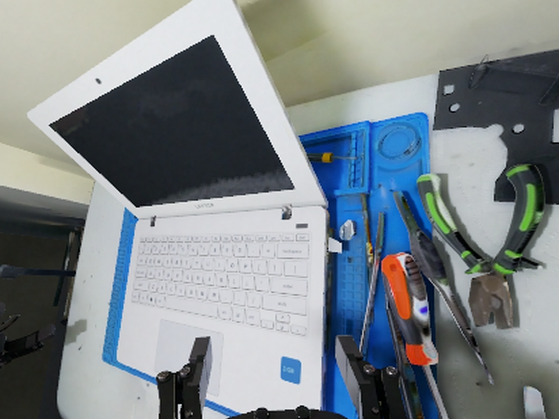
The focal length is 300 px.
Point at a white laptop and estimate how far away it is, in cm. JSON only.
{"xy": [208, 96], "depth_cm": 23.0}
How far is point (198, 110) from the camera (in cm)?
24.4
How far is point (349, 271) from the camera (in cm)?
27.3
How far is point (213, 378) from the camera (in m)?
0.310
